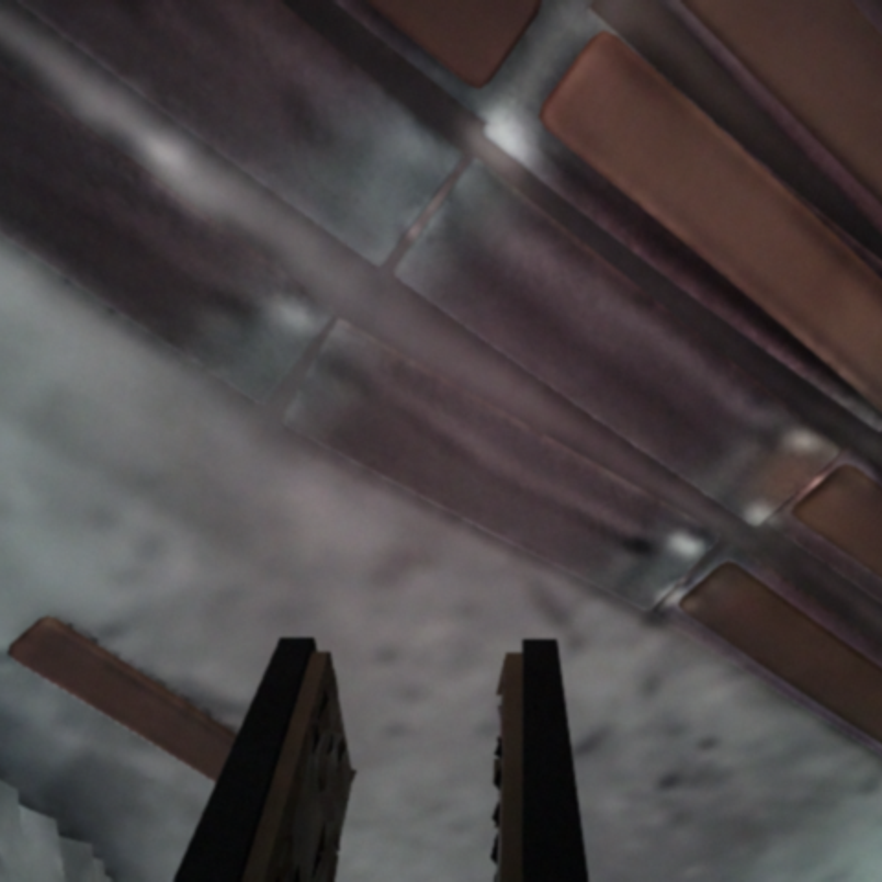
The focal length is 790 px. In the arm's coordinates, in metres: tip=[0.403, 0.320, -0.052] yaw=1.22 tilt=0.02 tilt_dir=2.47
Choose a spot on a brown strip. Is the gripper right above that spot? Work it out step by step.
Brown strip: at (113, 691)
Going straight down, the gripper lands at: (443, 565)
Gap right in the picture ≈ -0.059 m
Gap up in the picture ≈ -0.026 m
Picture right, in the arm's axes = (cos(yaw), sin(yaw)) = (cos(1.22), sin(1.22)) = (0.344, 0.939)
Picture up, in the arm's axes = (-sin(yaw), cos(yaw)) = (-0.939, 0.344)
Move = gap right × picture right + gap up × picture up = -0.059 × (0.344, 0.939) + (-0.026) × (-0.939, 0.344) = (0.004, -0.064) m
Goal = tip + move = (0.403, 0.320) + (0.004, -0.064) = (0.407, 0.256) m
Length of the move = √(0.004² + (-0.064)²) = 0.064 m
Lined up (within 0.02 m)? 0.064 ≥ 0.02, so no
